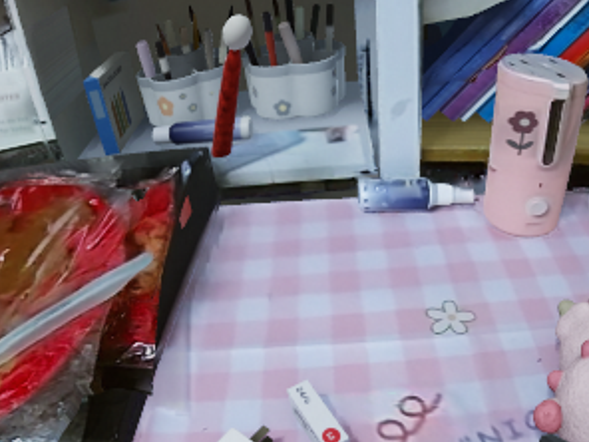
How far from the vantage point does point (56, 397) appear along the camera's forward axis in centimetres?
29.0

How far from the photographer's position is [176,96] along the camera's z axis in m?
0.645

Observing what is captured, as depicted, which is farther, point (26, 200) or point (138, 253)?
point (26, 200)

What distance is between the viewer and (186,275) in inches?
17.56

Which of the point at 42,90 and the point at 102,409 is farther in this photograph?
the point at 42,90

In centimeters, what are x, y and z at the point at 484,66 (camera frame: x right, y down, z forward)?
(20.8, -17.8, 52.5)

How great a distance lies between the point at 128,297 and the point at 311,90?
1.244ft

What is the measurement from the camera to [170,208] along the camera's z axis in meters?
0.437

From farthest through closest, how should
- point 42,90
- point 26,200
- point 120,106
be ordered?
point 120,106 > point 42,90 > point 26,200

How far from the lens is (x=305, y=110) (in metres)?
0.658

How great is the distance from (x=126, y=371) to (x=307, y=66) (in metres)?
0.439

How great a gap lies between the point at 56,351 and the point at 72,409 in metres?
0.051

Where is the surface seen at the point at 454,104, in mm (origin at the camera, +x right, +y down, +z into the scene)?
(182, -138, 556)

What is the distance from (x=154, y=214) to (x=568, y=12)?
0.479 meters

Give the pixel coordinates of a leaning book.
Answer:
(580, 44)

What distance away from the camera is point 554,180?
40.3cm

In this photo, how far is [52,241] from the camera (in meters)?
0.423

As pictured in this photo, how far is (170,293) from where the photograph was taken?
1.342 ft
